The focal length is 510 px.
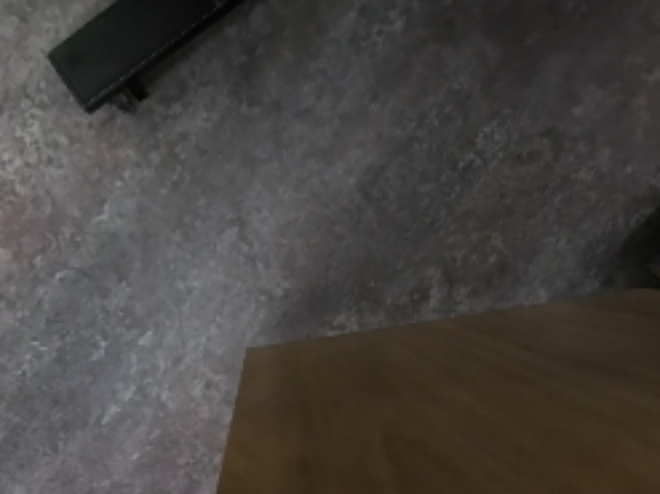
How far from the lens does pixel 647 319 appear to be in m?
0.475

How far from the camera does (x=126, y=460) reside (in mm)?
647

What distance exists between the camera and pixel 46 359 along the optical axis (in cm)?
63.7

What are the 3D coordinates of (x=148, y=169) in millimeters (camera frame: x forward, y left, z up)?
(661, 237, 90)

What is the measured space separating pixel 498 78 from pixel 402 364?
0.440m

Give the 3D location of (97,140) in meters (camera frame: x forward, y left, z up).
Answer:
(0.654, 0.298, 0.126)

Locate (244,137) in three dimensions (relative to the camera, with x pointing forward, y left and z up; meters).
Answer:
(0.678, 0.115, 0.127)

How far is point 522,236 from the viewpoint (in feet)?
2.369

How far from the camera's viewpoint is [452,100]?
712mm

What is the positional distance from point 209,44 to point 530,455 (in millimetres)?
605

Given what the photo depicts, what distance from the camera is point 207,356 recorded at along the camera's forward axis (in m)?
0.665

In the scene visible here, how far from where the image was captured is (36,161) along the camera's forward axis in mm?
643

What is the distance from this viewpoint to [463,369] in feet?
1.255

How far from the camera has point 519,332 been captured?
1.587 ft
